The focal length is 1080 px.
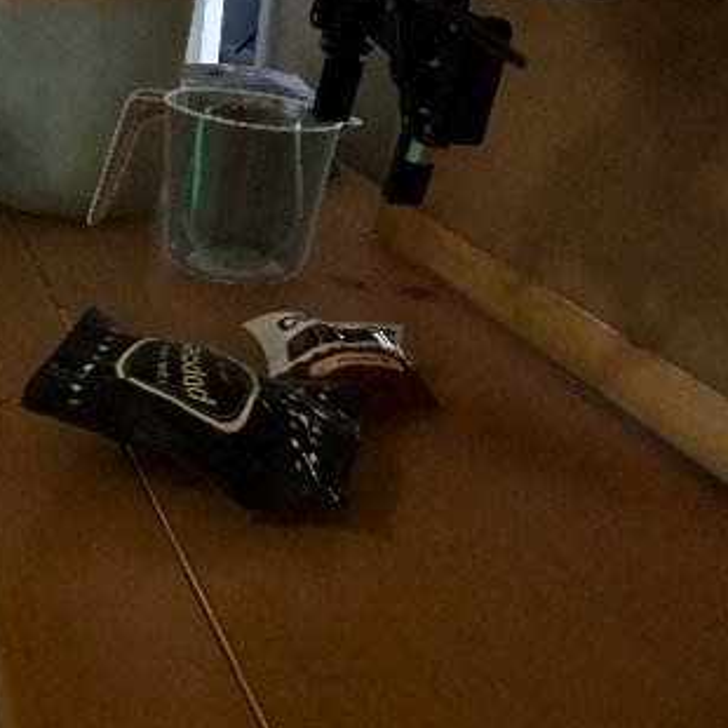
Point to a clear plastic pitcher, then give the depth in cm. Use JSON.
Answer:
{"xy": [221, 167], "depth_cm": 72.8}

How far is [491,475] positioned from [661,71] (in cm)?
26.9

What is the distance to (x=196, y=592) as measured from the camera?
43.7 cm

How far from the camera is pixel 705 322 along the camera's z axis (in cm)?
62.0

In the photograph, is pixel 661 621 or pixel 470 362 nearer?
pixel 661 621

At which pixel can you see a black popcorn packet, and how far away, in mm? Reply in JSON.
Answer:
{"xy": [290, 437], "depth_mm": 510}

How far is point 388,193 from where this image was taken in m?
0.541

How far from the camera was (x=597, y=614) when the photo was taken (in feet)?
1.554

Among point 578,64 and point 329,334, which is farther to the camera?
point 578,64

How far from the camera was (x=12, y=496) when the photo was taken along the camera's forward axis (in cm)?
47.8

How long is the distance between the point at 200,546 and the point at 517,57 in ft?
0.793

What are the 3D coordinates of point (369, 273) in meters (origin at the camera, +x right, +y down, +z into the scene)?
(0.004, -0.072, 0.857)

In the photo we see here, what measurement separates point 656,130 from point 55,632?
455mm

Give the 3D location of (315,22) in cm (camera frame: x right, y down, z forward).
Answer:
(-2.7, -18.9, 59.4)

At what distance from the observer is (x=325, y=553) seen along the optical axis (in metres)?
0.480

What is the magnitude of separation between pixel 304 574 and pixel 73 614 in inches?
3.92

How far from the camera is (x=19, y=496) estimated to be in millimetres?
479

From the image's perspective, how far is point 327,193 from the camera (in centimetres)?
107.4

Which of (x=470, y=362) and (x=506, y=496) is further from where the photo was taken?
(x=470, y=362)

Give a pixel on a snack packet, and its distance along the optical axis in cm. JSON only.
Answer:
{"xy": [344, 360], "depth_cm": 61.0}
